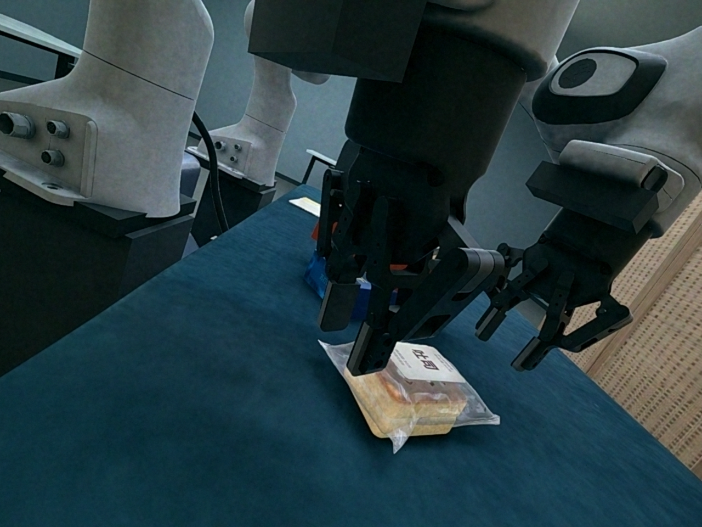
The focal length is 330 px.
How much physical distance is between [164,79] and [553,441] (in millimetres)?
561

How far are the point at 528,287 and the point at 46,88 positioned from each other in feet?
1.741

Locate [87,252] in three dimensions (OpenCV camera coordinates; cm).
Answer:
(-28.9, -1.2, 36.6)

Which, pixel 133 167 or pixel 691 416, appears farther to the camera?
pixel 691 416

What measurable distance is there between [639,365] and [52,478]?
1462mm

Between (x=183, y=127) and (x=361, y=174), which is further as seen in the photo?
(x=183, y=127)

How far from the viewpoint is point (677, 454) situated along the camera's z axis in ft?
2.907

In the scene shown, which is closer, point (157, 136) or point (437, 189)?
point (437, 189)

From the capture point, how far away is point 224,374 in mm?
241

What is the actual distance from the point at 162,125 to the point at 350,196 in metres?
0.294

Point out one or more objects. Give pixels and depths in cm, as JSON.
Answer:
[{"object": "bread", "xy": [412, 402], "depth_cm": 24.1}]

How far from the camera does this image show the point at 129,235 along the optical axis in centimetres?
36.4

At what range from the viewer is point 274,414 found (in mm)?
228

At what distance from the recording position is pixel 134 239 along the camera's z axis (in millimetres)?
363

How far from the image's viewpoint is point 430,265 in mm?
145

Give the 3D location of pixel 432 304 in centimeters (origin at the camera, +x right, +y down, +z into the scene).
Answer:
(3.5, 1.8, 14.3)

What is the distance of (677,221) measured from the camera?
120.7cm

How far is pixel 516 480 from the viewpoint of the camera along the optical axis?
278mm
